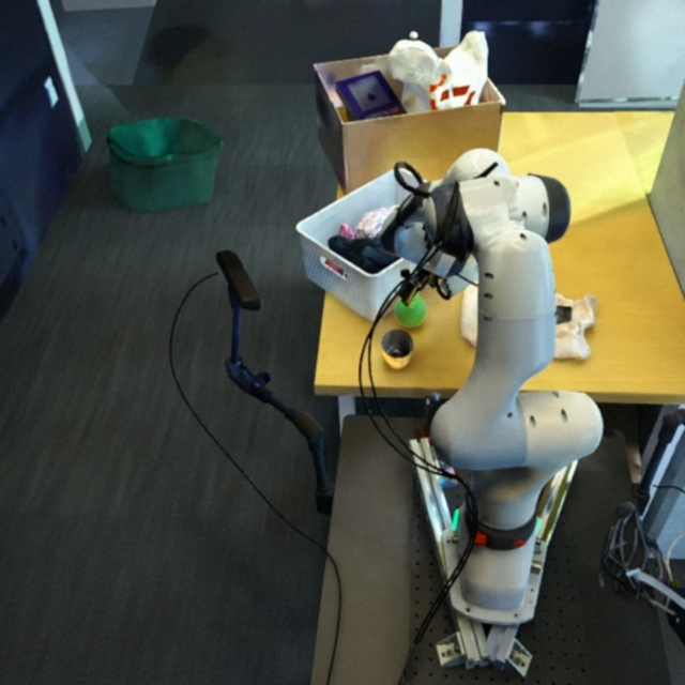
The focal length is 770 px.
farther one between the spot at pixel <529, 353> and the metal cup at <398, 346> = metal cup at <398, 346>
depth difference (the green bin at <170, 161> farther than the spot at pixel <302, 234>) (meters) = 1.44
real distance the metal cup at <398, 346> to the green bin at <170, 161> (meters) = 1.94
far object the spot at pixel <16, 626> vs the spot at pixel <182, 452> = spot at pixel <182, 452>
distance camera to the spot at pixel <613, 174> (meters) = 2.33
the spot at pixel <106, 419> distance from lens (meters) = 2.68
